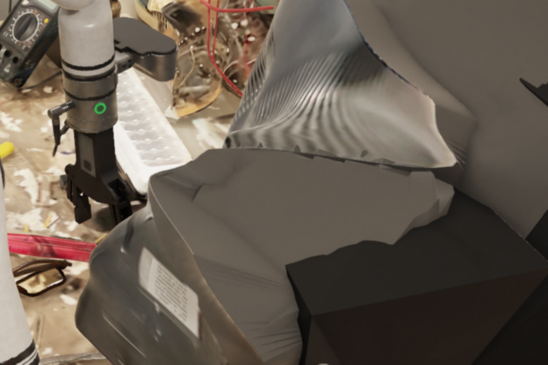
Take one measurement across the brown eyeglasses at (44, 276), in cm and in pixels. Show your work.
Actual size ~ 3.9 cm
Edge pixels: (39, 259), (49, 290)
Size in pixels = sqrt((49 - 39)**2 + (290 - 259)**2) = 33 px
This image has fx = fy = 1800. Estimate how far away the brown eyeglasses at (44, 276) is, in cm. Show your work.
Distance = focal length * actual size / size in pixels = 1800 * 3.9 / 33 = 212.7 cm
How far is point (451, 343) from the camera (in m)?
1.661
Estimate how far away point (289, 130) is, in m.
1.694
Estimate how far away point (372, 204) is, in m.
1.623
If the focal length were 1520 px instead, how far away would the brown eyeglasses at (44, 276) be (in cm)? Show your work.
Distance = focal length * actual size / size in pixels = 1520 * 3.9 / 33 = 179.6 cm
